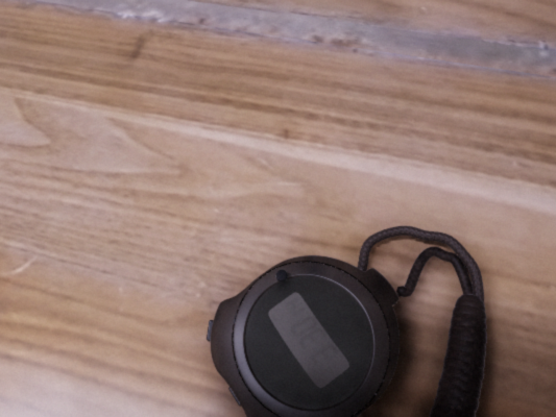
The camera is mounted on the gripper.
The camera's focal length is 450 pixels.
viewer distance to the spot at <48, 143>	22.5 cm
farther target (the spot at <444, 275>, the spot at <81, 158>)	the spot at <81, 158>
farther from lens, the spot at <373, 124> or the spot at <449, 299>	the spot at <373, 124>
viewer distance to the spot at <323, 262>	17.2 cm
